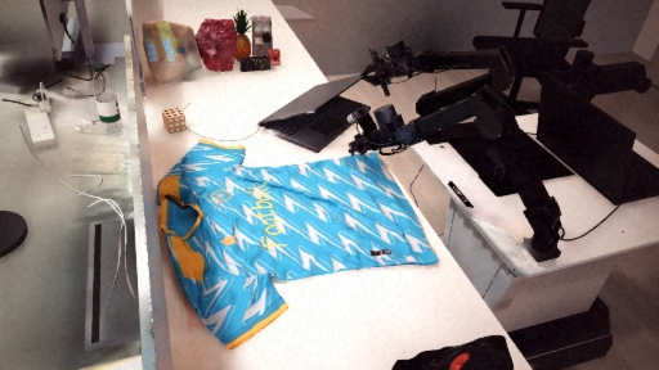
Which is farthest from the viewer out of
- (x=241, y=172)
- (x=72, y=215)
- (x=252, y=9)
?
(x=252, y=9)

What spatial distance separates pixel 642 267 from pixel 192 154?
2.126 metres

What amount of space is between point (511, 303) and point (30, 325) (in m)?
1.432

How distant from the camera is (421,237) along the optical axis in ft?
4.452

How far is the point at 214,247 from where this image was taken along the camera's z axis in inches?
49.39

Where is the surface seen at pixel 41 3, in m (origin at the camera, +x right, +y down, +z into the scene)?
(-0.886, -0.561, 1.591)

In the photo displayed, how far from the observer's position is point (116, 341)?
1.044 meters

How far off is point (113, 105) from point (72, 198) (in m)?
0.350

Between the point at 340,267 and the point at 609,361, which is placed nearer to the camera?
the point at 340,267

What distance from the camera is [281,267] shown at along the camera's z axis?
1.233 metres

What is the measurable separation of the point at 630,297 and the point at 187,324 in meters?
2.014

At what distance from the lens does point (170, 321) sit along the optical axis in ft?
3.586

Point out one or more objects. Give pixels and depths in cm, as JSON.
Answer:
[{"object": "plastic bottle", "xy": [106, 104], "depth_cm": 157.5}, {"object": "blue jersey", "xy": [219, 240], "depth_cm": 127.9}, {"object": "dark snack bag", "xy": [251, 67], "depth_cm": 205.8}, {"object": "bumpy red block", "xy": [222, 53], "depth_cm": 199.3}, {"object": "laptop", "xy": [296, 122], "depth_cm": 175.1}]

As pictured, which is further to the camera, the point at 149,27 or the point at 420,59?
the point at 149,27

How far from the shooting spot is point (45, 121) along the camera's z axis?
5.322 feet

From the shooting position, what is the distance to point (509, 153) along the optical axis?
1232 mm

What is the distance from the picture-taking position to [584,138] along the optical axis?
154.4 centimetres

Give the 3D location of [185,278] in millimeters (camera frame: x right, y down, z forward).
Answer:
(-318, 207, 1147)
